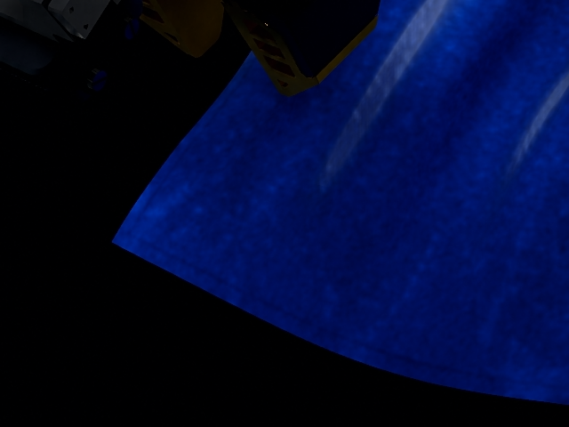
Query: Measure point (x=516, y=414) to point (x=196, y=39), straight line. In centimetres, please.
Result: 17.8 centimeters
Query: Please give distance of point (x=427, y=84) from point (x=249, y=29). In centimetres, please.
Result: 6.5 centimeters
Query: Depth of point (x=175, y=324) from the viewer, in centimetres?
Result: 54.1 centimeters
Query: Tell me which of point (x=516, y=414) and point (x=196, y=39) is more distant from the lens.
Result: point (x=196, y=39)
